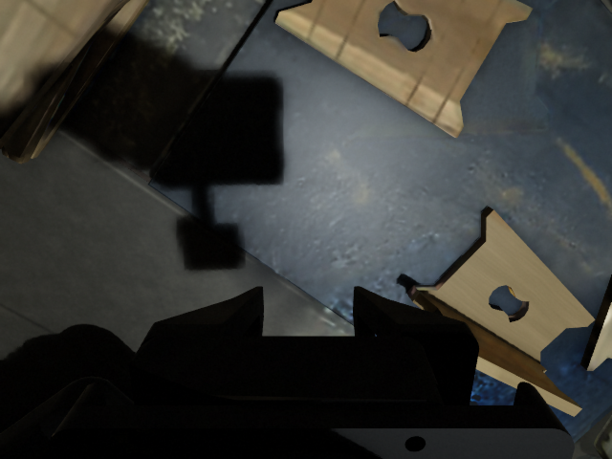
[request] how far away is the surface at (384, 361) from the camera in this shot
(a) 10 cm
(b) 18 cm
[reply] (a)
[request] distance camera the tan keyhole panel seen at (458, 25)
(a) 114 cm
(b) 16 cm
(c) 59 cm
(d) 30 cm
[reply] (d)
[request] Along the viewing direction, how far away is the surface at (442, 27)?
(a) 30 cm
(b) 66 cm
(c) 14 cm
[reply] (a)
